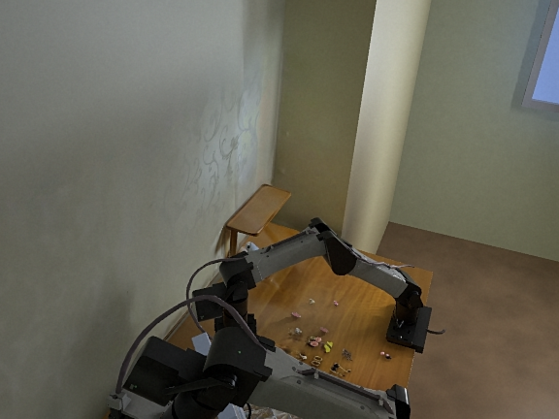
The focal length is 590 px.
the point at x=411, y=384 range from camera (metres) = 2.5
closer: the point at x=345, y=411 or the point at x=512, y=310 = point at x=345, y=411
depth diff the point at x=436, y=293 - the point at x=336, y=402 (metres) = 2.3
